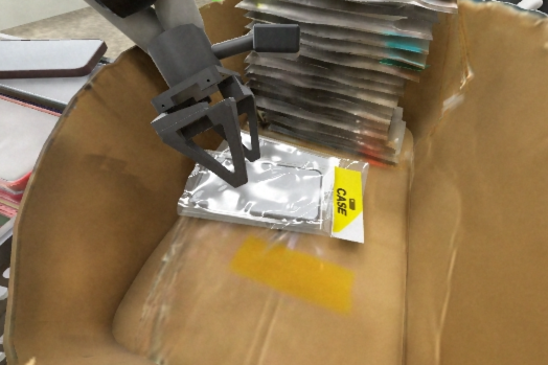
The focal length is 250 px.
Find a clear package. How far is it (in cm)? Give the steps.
Position in the image: (275, 189)
Opposite edges: (187, 179), (362, 206)
Size in pixels = sqrt((362 - 187)**2 + (206 - 179)**2) = 177 px
Actual size ~ 21.5 cm
Distance from the camera = focal length * actual size / size in pixels = 250 * 21.5 / 177 = 30.4 cm
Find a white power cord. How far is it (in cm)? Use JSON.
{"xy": [533, 1], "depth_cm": 30.8}
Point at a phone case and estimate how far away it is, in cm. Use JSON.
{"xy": [26, 52], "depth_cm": 27.9}
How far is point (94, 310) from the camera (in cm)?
21.9
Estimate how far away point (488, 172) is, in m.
0.212
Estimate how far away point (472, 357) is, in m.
0.157
